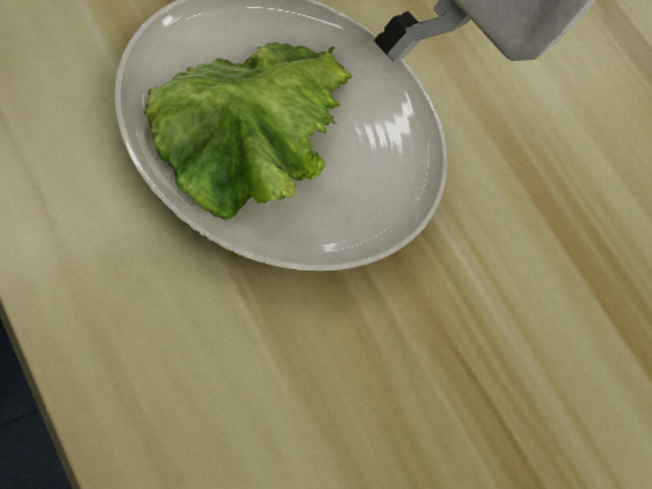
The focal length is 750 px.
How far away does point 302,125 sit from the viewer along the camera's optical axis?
41.9 centimetres

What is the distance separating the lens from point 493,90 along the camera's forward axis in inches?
20.96

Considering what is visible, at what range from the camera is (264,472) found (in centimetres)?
35.2

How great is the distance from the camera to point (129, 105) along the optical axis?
0.40 meters

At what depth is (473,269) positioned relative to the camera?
1.475 ft

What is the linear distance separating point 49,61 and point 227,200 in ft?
0.42

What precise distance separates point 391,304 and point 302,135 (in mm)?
106

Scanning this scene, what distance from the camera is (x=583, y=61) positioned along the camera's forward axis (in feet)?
1.92

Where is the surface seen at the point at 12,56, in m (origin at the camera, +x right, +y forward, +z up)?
(-0.168, 0.412, 0.101)

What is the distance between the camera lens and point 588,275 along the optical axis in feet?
1.57

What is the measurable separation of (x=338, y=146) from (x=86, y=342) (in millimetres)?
187

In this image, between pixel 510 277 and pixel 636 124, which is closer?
pixel 510 277

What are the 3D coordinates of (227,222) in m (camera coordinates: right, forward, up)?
(-0.051, 0.394, 0.012)

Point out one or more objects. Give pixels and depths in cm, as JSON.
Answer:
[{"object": "green lettuce", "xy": [218, 140], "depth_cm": 39.5}]

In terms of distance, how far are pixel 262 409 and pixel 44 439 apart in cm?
73.5

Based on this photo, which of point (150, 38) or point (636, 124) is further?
point (636, 124)

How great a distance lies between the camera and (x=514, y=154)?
1.669 ft
